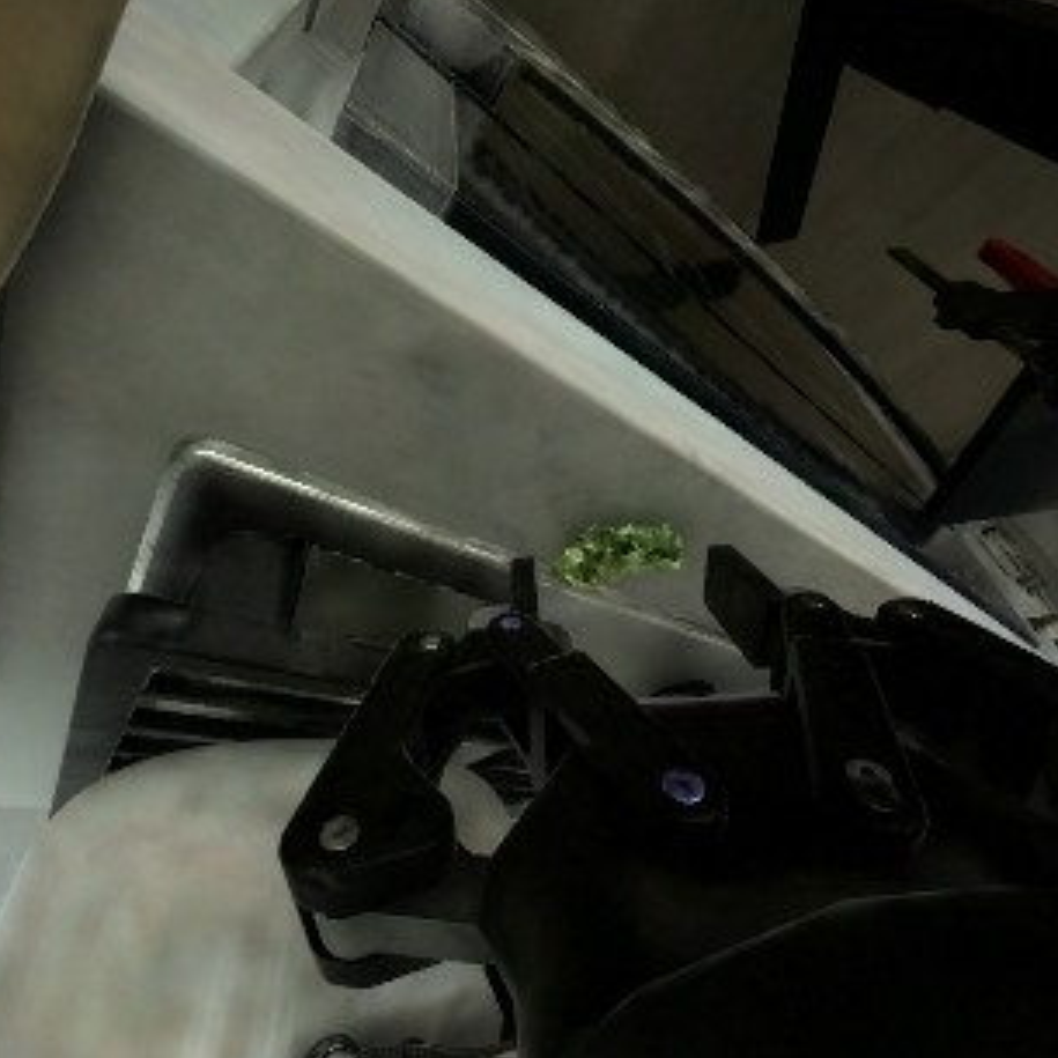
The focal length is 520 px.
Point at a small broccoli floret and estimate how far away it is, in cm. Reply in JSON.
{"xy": [581, 563], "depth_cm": 17.3}
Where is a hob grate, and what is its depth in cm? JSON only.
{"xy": [241, 633], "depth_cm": 15.2}
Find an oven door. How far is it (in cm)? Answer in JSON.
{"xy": [438, 8], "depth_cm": 23.9}
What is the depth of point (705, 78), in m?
0.818
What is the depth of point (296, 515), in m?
0.158
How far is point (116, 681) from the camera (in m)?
0.153
